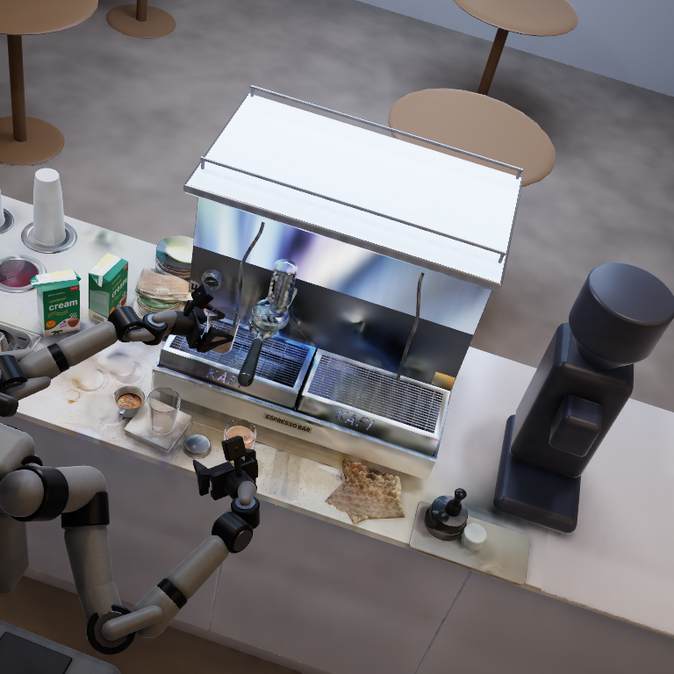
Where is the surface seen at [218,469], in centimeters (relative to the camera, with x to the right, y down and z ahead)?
(-24.6, 27.6, 193.5)

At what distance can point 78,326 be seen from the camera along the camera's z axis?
2417mm

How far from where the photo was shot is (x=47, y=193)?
2.514m

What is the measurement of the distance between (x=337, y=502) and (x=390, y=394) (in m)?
0.288

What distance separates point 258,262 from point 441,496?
0.700 metres

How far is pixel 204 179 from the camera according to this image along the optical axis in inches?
78.27

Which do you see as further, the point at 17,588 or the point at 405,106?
the point at 405,106

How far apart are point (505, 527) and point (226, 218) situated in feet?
3.245

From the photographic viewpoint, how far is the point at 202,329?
2100 mm

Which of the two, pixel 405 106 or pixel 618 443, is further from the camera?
pixel 405 106

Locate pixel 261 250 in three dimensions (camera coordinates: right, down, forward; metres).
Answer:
(-0.176, -0.201, 2.157)

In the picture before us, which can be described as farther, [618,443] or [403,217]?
[618,443]

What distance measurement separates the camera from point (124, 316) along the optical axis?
2.019m

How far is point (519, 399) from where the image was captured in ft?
8.375

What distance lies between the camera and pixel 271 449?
227.0cm

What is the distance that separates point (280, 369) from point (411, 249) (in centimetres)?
48.5

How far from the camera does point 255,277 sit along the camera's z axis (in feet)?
7.273
